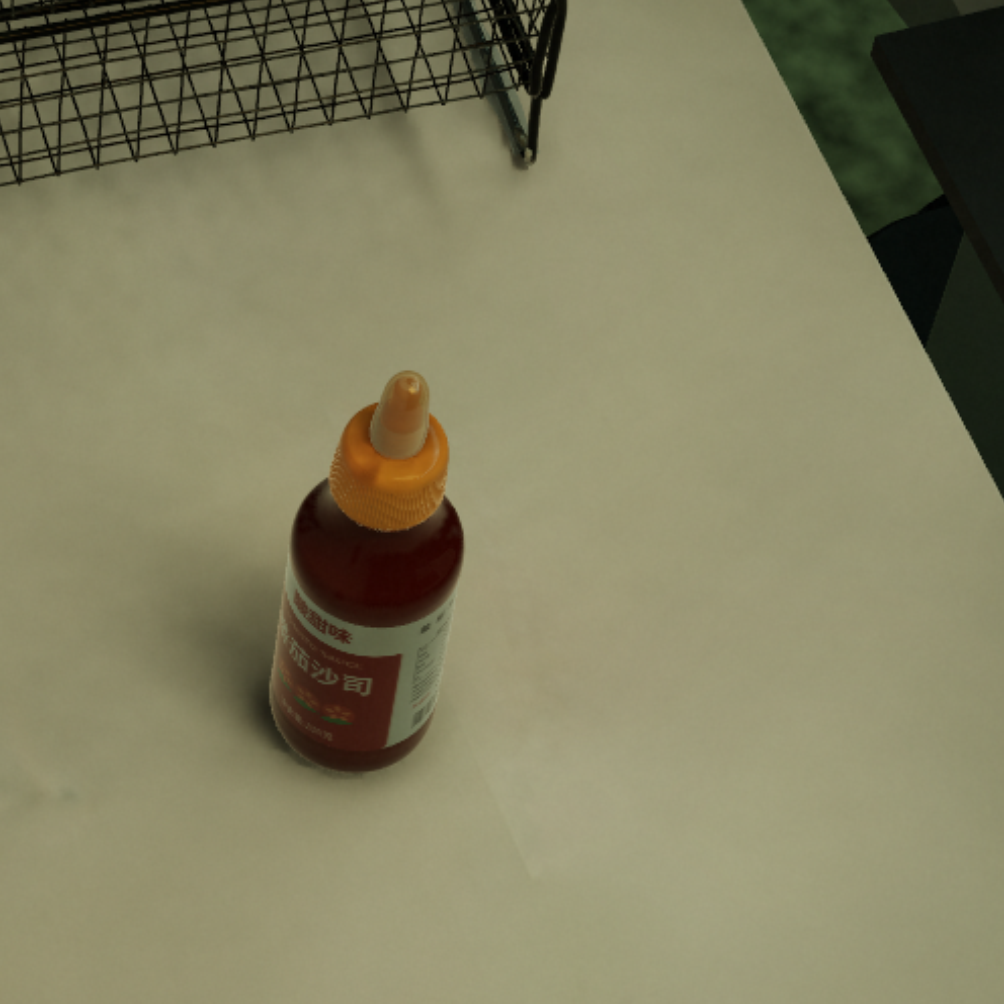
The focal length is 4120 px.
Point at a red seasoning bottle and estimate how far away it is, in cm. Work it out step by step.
Location: (365, 626)
Edge pixels: (279, 617), (449, 641)
Apparent size = √((449 - 279)² + (641 - 617)²) = 172 px
Actual size ≈ 5.0 cm
Depth = focal length · actual size / apparent size = 4120 · 5.0 / 172 = 119.8 cm
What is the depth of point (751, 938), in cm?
122.0
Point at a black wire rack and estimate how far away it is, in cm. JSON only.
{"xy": [478, 45], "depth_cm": 130.1}
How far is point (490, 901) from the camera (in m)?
1.22
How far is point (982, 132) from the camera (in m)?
1.36
